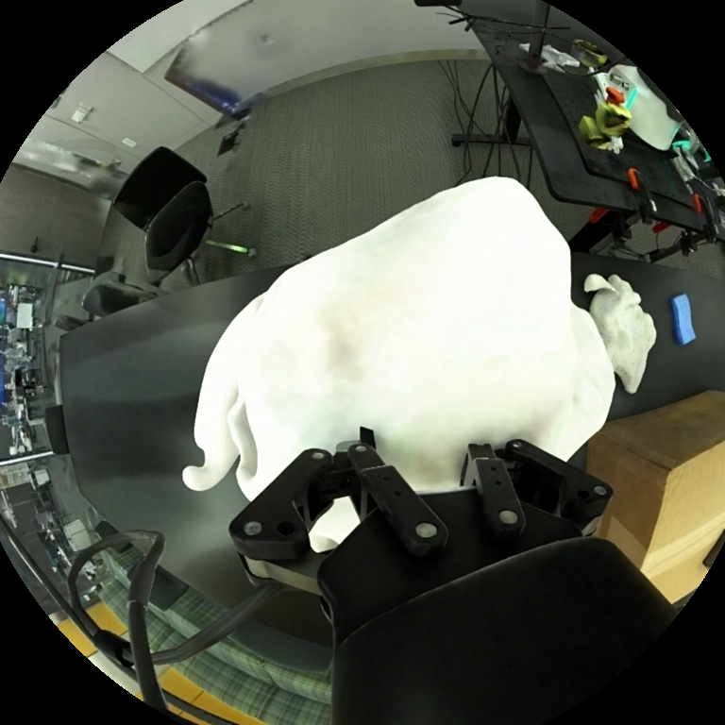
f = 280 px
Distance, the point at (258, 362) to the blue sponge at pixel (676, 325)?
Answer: Approx. 81 centimetres
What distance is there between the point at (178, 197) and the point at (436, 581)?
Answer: Approx. 172 centimetres
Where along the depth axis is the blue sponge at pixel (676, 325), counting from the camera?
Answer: Approx. 34 centimetres
